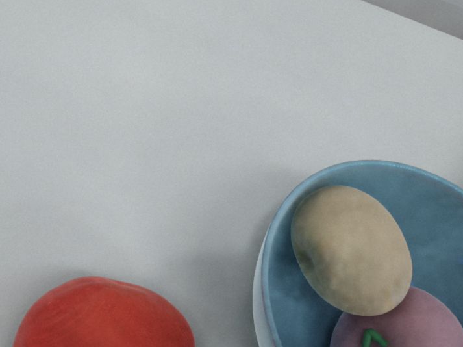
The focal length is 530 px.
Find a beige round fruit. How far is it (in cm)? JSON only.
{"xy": [369, 266], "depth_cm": 24.3}
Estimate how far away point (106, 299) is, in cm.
23.2
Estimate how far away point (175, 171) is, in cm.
34.5
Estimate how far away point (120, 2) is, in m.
0.421
